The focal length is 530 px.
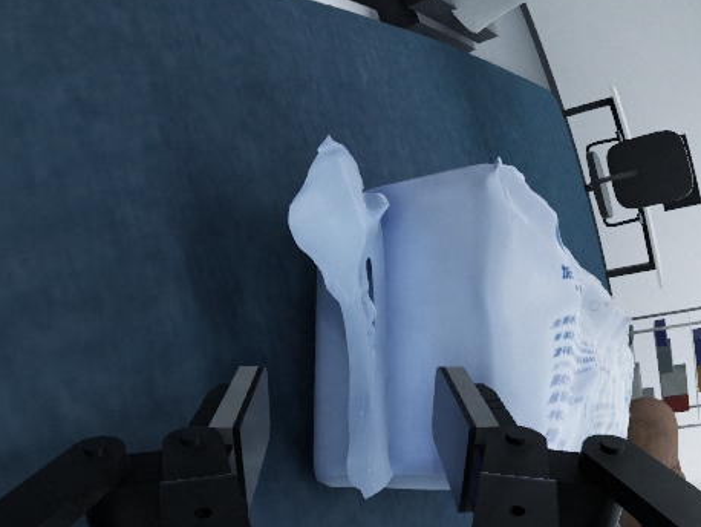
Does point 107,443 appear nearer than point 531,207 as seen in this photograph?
Yes

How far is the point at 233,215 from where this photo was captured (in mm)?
189

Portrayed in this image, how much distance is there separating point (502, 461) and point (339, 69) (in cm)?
23.5

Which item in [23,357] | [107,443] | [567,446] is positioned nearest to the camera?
[107,443]

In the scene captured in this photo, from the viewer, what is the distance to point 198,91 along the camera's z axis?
0.19m

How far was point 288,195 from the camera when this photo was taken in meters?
0.22

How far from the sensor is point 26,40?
131 mm

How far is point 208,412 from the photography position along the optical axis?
0.377 feet

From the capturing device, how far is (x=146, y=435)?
14.1cm

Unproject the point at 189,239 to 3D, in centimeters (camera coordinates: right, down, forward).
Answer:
(-5.4, -0.8, 17.0)

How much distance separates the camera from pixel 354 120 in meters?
0.27

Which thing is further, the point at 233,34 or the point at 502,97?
the point at 502,97

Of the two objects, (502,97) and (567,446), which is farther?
(502,97)

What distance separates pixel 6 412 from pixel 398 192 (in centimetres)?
14.4

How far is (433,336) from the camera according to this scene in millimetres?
165

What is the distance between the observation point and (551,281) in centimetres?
16.6

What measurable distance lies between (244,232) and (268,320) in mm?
34

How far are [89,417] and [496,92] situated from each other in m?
0.51

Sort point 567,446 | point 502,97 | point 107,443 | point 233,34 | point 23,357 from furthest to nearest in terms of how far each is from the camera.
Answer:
point 502,97
point 233,34
point 567,446
point 23,357
point 107,443

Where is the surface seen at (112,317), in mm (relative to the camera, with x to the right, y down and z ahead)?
(-69, 15, 141)

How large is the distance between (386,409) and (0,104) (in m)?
0.15

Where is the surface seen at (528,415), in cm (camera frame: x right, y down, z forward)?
(5.5, 4.6, 14.9)

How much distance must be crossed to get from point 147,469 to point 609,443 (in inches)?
3.50
